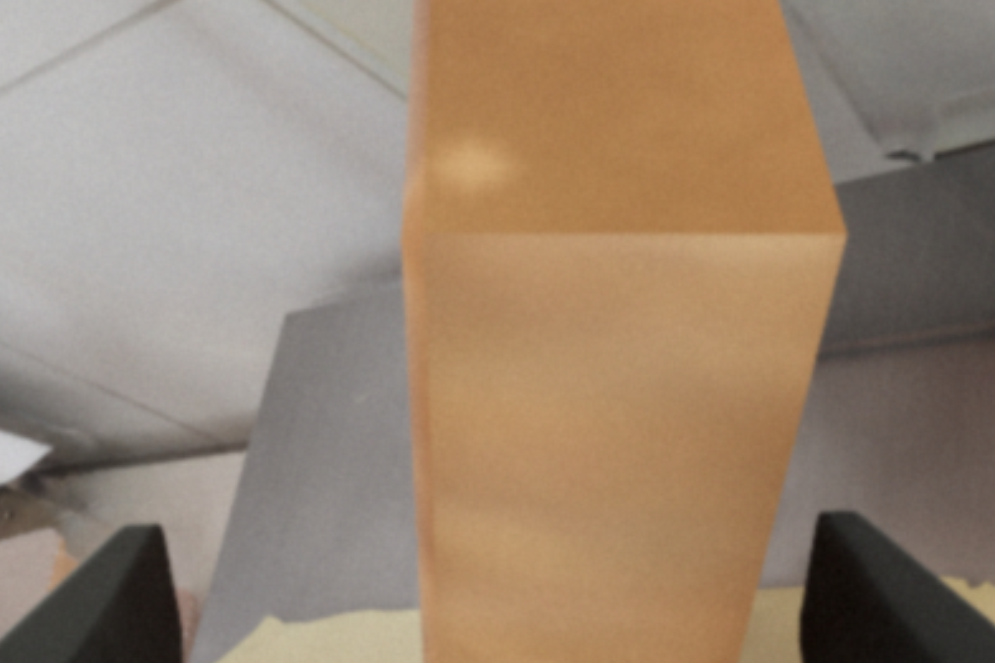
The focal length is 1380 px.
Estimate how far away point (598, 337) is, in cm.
6.5
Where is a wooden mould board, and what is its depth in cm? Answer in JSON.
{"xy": [654, 41], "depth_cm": 7.2}
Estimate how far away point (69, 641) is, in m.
0.085
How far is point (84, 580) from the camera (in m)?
0.094
